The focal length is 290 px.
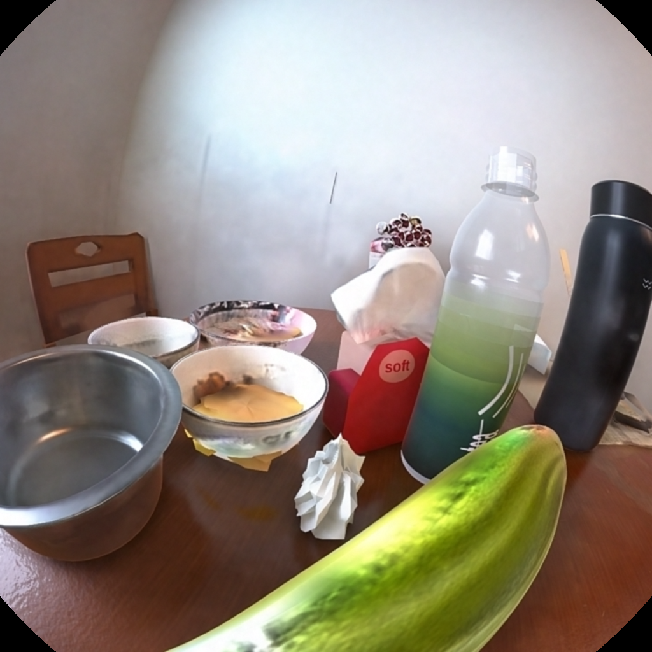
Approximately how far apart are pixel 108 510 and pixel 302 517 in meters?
0.107

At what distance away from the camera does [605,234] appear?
178 millimetres

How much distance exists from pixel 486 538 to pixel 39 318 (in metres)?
0.897

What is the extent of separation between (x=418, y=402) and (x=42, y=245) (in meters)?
0.899

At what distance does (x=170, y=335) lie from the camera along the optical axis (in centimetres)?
28.3

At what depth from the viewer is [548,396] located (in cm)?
25.1

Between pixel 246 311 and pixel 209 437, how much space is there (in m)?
0.271

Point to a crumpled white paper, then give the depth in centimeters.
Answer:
(336,495), 13.2 centimeters

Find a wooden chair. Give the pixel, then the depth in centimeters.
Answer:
(101, 298), 69.7 centimeters

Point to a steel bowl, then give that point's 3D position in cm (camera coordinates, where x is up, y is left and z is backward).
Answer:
[107, 488], at (-6.1, 8.2, -7.5)

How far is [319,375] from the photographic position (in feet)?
0.709

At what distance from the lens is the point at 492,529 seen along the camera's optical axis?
79mm

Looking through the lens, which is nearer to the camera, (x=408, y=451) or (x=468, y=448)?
(x=468, y=448)

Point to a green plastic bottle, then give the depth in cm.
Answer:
(479,279), 14.8 cm

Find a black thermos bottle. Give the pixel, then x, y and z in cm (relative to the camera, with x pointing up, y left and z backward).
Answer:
(614, 269), at (5.3, -26.9, -17.3)

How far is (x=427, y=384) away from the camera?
0.186 metres

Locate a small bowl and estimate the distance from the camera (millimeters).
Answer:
(243, 426), 144 millimeters

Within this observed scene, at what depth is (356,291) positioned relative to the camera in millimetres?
215

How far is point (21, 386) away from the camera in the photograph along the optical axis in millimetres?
126

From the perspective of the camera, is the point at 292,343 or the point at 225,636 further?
the point at 292,343

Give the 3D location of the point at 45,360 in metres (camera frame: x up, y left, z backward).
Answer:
(-0.026, 0.211, -0.146)

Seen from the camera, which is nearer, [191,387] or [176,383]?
[176,383]

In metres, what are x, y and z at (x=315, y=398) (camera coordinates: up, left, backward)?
(-0.054, 0.008, -0.212)
